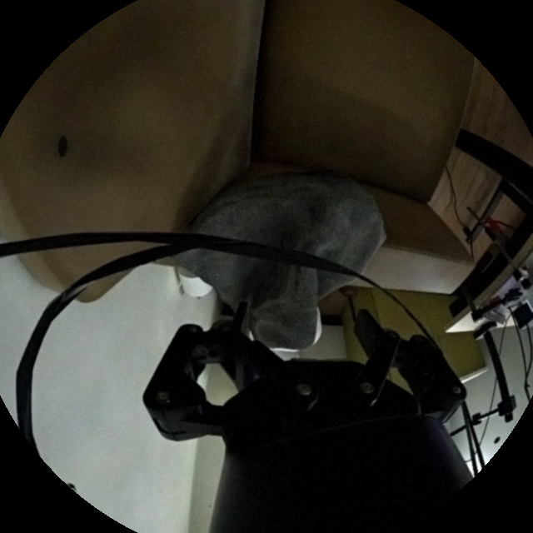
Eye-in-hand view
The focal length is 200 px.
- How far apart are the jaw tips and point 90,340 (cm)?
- 36.7 cm
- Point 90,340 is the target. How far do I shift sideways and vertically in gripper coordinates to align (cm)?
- left by 34.6 cm and down by 11.4 cm
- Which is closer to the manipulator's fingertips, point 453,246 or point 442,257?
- point 442,257
